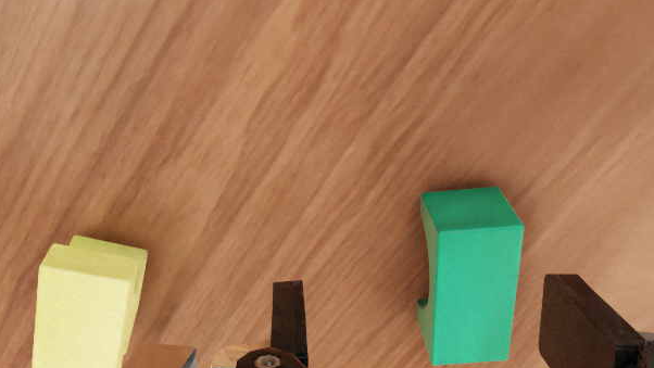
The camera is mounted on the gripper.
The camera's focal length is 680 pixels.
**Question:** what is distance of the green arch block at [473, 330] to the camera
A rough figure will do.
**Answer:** Roughly 25 centimeters

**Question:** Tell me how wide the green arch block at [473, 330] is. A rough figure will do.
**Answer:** Roughly 3 centimeters

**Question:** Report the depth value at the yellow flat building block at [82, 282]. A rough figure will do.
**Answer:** Roughly 22 centimeters

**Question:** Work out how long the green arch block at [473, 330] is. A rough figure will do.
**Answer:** Roughly 7 centimeters

